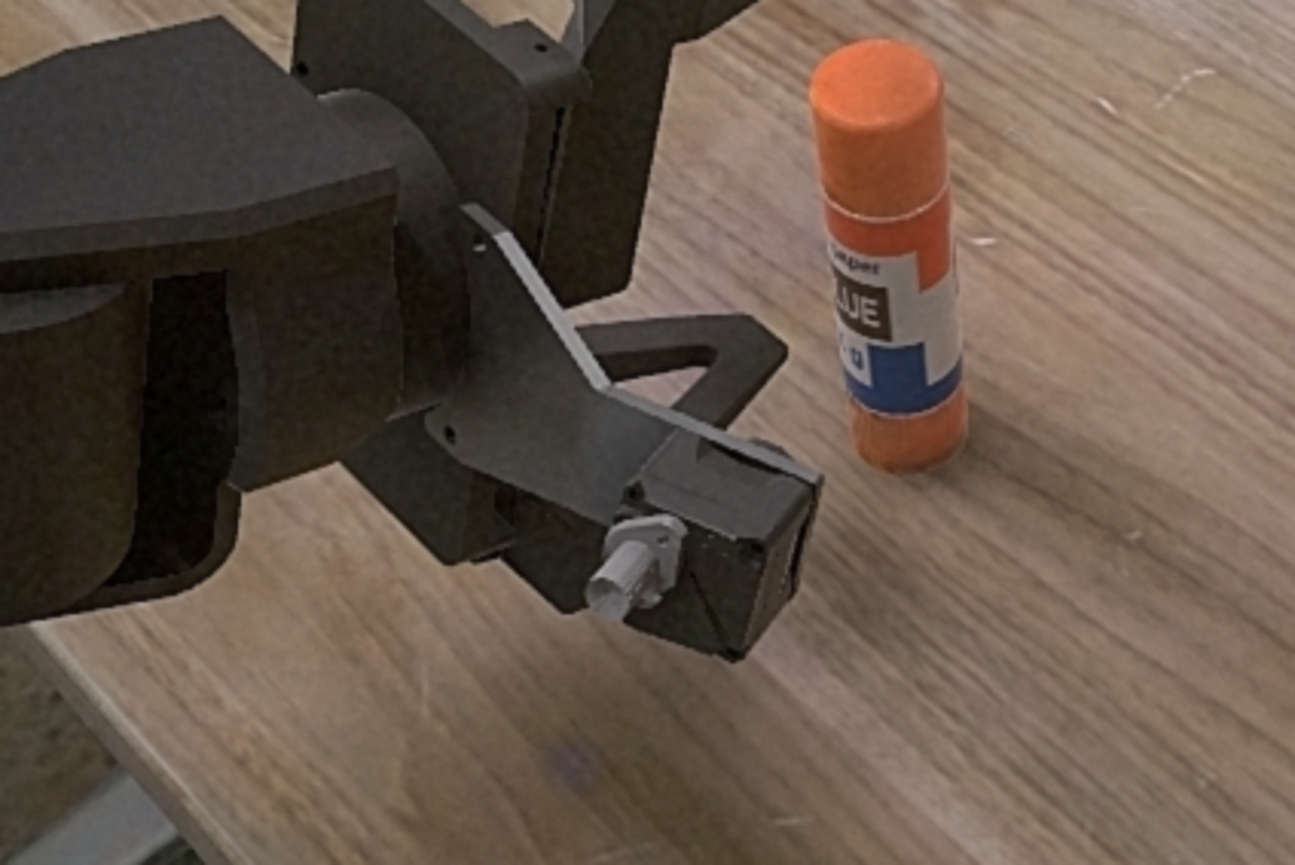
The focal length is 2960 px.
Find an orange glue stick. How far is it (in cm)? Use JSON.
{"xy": [893, 276], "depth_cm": 60.0}
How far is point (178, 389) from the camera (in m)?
0.478
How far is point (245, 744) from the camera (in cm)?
61.6
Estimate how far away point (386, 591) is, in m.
0.640
